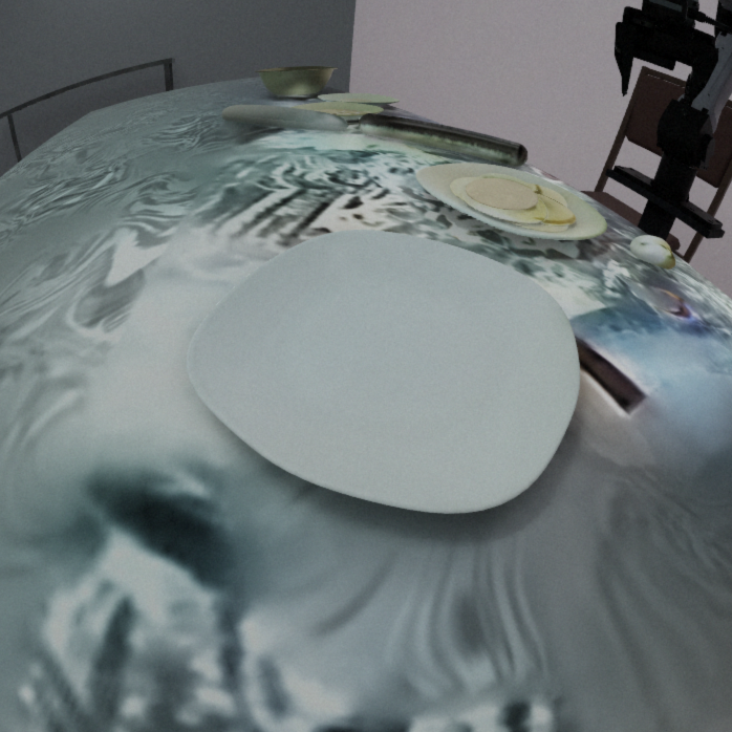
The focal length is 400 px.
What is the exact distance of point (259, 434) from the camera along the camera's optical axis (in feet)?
0.47

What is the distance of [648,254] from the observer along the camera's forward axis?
297 mm

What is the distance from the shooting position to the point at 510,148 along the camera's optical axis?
45.7 centimetres

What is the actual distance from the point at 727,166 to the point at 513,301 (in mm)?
1106

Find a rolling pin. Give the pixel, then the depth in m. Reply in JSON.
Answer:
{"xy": [407, 131], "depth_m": 0.506}

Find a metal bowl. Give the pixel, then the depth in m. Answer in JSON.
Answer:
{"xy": [280, 85], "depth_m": 0.902}

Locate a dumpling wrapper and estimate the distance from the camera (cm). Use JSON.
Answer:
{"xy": [506, 196], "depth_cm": 34.1}

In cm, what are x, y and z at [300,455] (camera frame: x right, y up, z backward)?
(-2.4, -3.2, -14.0)

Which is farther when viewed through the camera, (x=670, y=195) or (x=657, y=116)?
(x=657, y=116)

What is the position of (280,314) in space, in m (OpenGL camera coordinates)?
(-0.047, 0.028, -0.211)

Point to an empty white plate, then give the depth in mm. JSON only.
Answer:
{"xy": [416, 375], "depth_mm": 186}

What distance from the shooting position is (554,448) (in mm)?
140

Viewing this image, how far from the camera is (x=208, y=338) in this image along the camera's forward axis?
181mm

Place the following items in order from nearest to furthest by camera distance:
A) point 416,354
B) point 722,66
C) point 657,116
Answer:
point 416,354 < point 722,66 < point 657,116

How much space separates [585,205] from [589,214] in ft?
0.07

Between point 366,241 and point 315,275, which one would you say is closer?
point 315,275

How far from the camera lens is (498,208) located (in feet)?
1.08

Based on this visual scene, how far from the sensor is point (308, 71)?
87.1cm

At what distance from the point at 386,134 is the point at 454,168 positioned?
192 millimetres

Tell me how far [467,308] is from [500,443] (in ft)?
0.32

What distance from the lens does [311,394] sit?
0.576 ft
